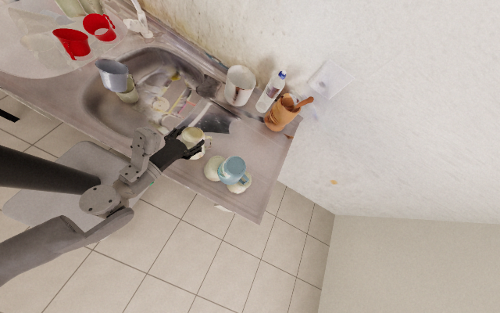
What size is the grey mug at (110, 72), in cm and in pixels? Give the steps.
Actual size: about 10.9 cm
Edge pixels: (109, 89), (112, 60)
Size in pixels = sqrt((112 - 109)^2 + (89 - 60)^2) = 29 px
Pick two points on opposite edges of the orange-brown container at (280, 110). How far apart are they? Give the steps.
Actual size: about 10.7 cm
Edge pixels: (274, 104), (291, 121)
Size in pixels = sqrt((291 - 274)^2 + (121 - 104)^2) = 24 px
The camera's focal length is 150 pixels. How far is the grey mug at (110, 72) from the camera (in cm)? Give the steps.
Depth = focal length * actual size / size in pixels = 150 * 10.9 / 29 = 56.4 cm
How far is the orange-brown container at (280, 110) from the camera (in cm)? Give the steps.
Depth = focal length * actual size / size in pixels = 150 * 10.7 / 24 = 66.9 cm
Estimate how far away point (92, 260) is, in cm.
101.1
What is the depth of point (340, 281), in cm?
134.2
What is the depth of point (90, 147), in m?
0.982
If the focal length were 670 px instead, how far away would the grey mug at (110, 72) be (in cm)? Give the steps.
Depth = focal length * actual size / size in pixels = 670 * 10.9 / 29 = 251.8 cm
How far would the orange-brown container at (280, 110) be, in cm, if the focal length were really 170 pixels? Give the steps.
Depth = focal length * actual size / size in pixels = 170 * 10.7 / 24 = 75.8 cm
